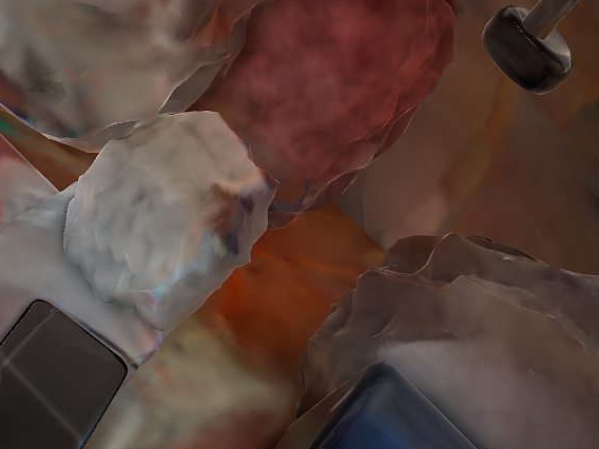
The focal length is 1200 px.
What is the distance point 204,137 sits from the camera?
674 millimetres

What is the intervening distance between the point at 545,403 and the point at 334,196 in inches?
8.36

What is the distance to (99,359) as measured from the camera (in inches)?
24.64

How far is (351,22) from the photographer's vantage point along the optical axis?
2.341 feet

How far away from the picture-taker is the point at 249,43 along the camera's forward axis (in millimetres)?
745

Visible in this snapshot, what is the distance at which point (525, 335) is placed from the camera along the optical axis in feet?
2.195

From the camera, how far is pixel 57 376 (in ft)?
1.970

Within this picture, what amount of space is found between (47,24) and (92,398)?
197mm

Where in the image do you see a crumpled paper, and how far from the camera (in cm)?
(214, 199), 65.9 cm

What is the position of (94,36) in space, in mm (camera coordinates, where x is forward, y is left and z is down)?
(644, 110, -101)

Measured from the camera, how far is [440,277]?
70.9cm

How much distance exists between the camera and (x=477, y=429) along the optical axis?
672 mm

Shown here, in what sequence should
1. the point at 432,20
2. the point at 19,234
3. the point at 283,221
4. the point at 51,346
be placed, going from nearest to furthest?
the point at 51,346
the point at 19,234
the point at 432,20
the point at 283,221

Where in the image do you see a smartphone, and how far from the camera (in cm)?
[43, 422], 57.7 cm

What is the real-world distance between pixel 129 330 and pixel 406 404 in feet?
0.514

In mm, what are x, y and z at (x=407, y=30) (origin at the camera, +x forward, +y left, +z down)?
(715, -65, -116)

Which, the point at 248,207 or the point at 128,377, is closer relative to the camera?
the point at 128,377

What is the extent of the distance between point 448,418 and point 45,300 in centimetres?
23.4

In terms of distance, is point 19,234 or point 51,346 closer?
point 51,346
